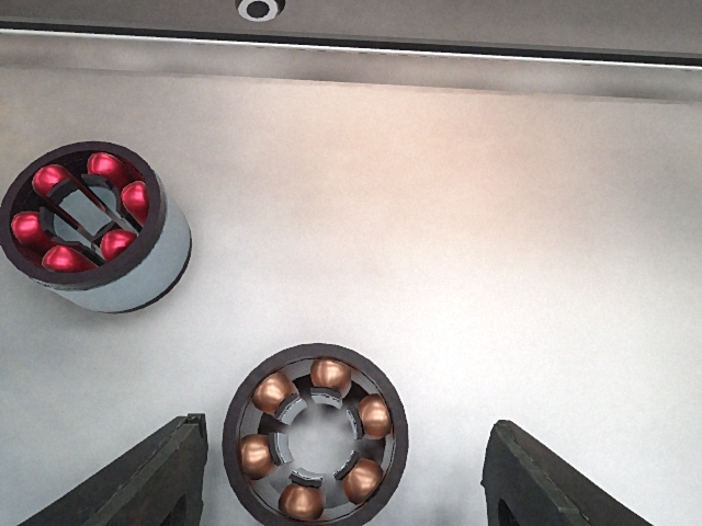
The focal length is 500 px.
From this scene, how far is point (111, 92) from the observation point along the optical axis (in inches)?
5.85

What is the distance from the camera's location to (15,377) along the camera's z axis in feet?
0.391

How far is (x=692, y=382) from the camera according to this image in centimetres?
12.1

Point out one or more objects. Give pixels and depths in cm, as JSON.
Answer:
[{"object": "black rimmed cylinder", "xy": [272, 374], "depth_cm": 9.8}]

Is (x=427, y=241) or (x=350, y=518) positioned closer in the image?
(x=350, y=518)

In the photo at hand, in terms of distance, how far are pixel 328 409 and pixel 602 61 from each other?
119 millimetres

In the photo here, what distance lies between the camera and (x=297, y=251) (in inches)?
5.18

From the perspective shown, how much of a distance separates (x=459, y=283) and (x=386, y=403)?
0.144ft

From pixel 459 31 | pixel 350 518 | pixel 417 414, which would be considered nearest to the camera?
pixel 350 518

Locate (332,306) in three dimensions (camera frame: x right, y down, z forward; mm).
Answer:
(-5, 11, 126)

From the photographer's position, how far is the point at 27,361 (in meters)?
0.121

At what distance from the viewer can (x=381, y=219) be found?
0.135 metres

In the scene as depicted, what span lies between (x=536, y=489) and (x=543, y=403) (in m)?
0.054

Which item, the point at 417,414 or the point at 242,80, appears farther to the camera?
the point at 242,80

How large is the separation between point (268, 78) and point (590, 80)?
0.095 meters

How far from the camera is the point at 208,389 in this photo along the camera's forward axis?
11.9cm

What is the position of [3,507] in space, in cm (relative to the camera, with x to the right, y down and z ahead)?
(-7.6, 5.4, 10.9)

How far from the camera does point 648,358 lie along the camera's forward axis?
123 millimetres
